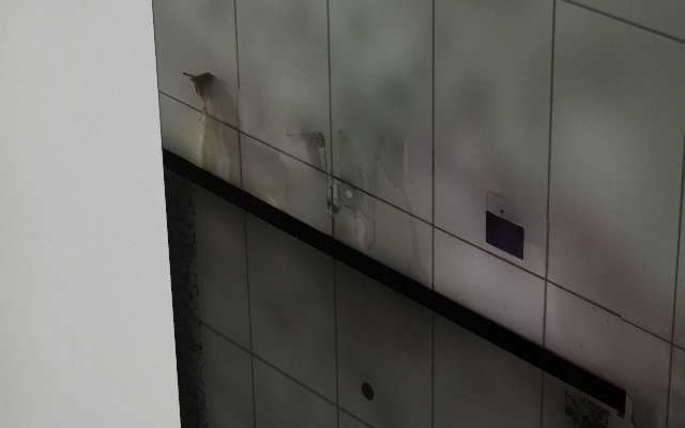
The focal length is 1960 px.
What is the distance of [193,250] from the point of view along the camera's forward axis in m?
4.844

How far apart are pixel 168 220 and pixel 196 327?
285 millimetres

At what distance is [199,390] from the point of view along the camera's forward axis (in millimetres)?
5036

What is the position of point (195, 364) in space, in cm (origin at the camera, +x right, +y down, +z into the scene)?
(-37.7, 38.5, 501.2)

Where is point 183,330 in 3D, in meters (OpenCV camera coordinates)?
(-0.407, 0.297, 5.003)

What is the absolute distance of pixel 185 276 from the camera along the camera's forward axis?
4.911 metres

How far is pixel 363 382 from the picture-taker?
444.8 cm

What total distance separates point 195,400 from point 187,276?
0.368m

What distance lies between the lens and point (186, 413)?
5.127m

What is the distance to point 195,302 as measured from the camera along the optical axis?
193.46 inches

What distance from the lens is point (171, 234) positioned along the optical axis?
4.899m

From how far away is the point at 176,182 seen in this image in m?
4.804

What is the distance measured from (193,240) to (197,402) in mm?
487

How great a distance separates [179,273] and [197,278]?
0.079 metres

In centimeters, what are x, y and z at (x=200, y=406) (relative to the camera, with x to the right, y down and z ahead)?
(-36.7, 49.7, 505.8)

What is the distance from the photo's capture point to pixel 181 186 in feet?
15.720
